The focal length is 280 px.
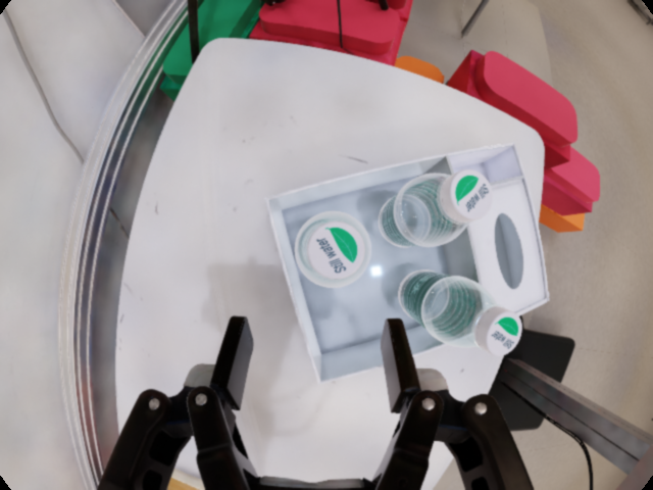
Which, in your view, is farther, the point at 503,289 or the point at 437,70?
the point at 437,70

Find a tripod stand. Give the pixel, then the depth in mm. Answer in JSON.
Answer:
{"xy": [193, 13], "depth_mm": 287}

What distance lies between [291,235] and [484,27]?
145.2 cm

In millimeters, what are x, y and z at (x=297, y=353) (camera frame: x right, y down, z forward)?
(-38, 142, 339)

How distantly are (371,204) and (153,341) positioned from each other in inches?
14.59

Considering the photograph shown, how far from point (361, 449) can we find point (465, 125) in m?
0.511

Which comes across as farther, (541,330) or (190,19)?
(541,330)

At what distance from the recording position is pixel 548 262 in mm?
883

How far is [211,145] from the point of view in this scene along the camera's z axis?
0.341m

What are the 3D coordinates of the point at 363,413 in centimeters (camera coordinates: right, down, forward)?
(5.3, 24.0, 33.8)

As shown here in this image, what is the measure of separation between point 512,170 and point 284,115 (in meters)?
0.307

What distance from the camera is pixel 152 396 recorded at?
0.245ft

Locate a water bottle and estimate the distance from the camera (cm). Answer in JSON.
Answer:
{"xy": [434, 307], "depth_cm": 21.2}

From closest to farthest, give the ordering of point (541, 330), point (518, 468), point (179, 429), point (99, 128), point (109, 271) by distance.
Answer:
point (518, 468) < point (179, 429) < point (99, 128) < point (109, 271) < point (541, 330)

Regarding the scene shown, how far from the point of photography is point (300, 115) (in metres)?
0.342

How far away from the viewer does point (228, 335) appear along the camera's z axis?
0.344 ft

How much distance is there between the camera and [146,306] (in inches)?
13.34

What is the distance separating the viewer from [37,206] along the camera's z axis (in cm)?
28.1

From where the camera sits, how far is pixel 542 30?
0.897 m
